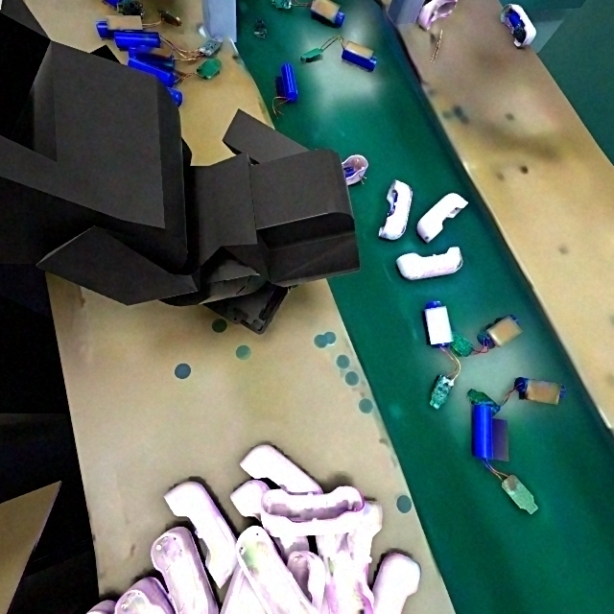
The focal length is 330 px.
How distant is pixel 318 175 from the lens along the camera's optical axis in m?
0.150

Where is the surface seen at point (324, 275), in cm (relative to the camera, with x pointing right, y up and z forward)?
(1.0, 1.7, 18.5)

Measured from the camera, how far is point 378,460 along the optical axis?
1.192 ft

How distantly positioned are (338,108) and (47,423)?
646mm

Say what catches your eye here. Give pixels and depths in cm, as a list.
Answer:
- shell [184, 558]: 30.7 cm
- beige sided battery [543, 389]: 41.4 cm

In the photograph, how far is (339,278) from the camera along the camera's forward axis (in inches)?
17.22

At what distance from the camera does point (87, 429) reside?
0.328 m

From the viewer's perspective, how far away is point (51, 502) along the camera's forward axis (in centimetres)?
32.2

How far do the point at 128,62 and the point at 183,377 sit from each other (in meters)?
0.439

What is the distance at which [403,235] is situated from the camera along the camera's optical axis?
476mm

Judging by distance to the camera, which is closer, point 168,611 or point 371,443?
point 168,611

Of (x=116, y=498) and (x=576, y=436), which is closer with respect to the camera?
(x=116, y=498)

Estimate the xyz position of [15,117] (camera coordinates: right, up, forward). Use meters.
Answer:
(-0.107, 0.070, 0.122)

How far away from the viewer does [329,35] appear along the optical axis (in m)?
0.581

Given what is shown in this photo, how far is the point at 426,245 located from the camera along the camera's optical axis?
1.565 ft

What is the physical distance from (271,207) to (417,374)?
333 mm

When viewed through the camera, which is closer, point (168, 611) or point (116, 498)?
point (168, 611)

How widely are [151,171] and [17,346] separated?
1.348ft
